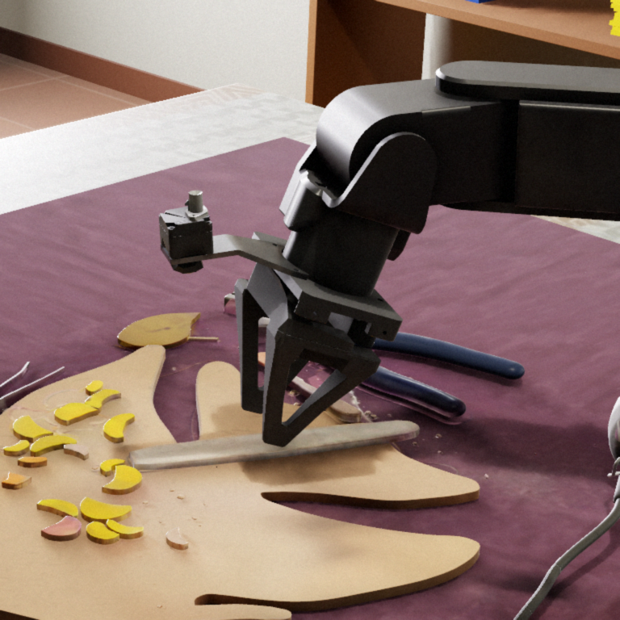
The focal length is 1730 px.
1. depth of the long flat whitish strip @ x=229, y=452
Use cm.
It's 101.6 cm away.
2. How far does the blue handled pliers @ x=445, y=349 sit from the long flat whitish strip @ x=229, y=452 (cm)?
21.1 cm
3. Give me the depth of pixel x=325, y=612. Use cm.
88.3 cm or so.
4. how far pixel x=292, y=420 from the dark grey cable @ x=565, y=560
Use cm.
I'd say 18.7 cm.
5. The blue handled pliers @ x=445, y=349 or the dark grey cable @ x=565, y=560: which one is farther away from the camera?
The blue handled pliers is the more distant one.
